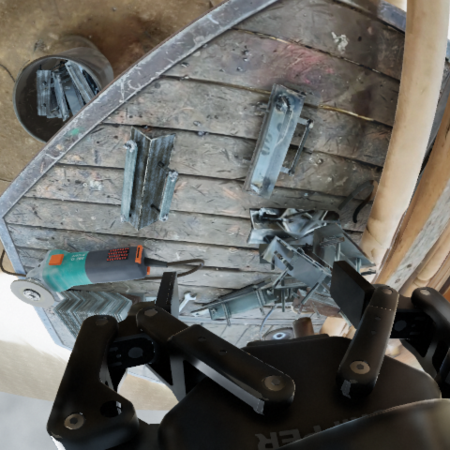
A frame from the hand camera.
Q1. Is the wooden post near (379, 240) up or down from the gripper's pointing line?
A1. down

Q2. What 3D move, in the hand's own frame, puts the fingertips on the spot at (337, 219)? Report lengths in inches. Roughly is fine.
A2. right 9 in, down 2 in, forward 13 in

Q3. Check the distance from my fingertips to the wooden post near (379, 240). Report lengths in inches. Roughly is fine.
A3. 18 in

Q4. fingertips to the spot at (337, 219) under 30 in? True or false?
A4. true

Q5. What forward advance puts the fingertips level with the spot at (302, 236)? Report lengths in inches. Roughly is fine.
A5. 13 in

